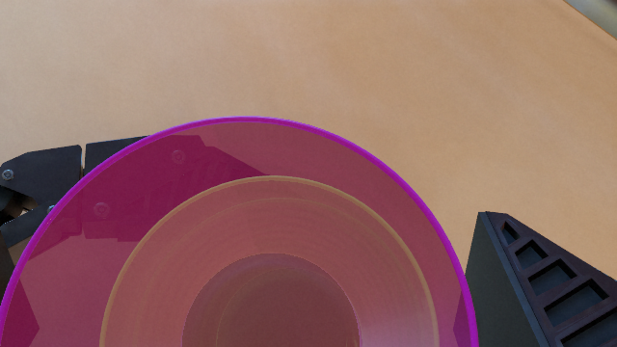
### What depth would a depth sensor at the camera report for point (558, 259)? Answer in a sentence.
The camera sees point (558, 259) at a depth of 7.3 centimetres.

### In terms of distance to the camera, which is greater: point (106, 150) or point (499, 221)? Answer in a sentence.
For point (106, 150) versus point (499, 221), the deeper object is point (106, 150).

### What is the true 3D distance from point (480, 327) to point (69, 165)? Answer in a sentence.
The estimated distance from point (69, 165) to point (480, 327) is 12.4 centimetres.

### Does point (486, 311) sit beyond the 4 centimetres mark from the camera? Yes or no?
yes

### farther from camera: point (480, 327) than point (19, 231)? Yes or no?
no

